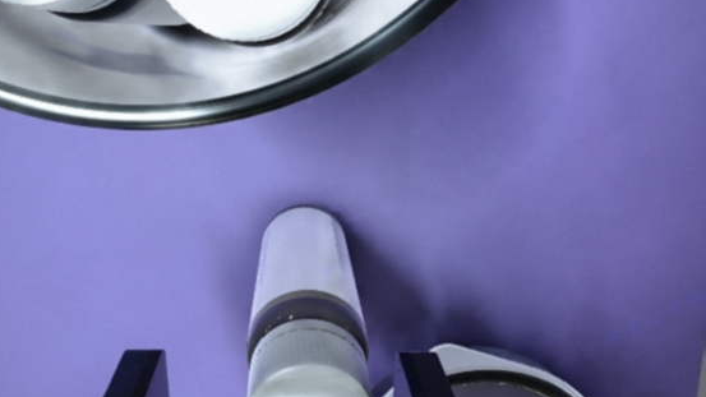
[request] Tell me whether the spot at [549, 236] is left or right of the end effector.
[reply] Should be right.
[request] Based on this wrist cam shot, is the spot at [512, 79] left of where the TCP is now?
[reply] No.
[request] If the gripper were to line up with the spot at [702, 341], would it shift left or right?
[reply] Right.
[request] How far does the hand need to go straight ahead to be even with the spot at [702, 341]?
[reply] 6.0 cm along the approach axis.
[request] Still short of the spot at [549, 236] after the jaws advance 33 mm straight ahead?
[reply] Yes.
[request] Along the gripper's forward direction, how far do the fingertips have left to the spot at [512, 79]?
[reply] Around 6.1 cm to go.
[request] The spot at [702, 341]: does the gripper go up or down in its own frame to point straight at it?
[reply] Move the gripper down.
